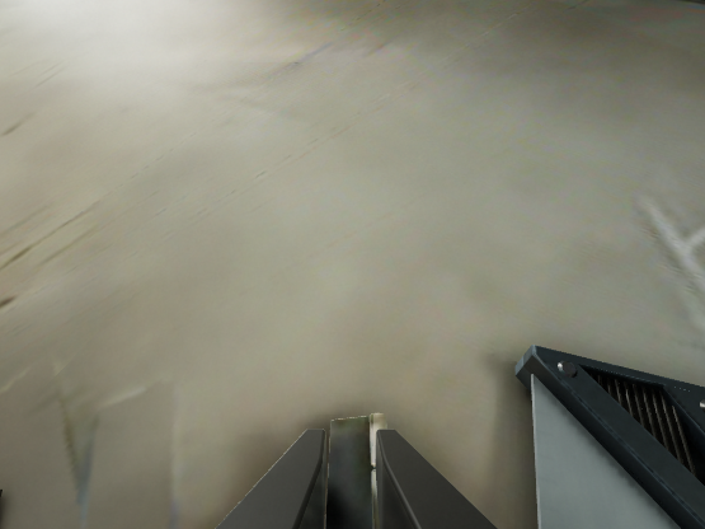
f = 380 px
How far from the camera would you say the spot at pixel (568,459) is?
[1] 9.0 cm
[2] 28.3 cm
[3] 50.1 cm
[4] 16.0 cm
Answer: [1]
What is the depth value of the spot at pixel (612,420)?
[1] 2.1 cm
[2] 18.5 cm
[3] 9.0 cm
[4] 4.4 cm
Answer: [3]
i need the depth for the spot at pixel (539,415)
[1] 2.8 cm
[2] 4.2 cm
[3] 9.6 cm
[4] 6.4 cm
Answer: [3]
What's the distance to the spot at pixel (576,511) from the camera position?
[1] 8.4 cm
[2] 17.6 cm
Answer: [1]
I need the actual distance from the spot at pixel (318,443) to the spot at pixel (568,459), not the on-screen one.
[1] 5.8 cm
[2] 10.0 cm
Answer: [1]
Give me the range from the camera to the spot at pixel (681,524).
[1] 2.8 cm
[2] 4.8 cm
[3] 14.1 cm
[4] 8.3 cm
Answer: [4]
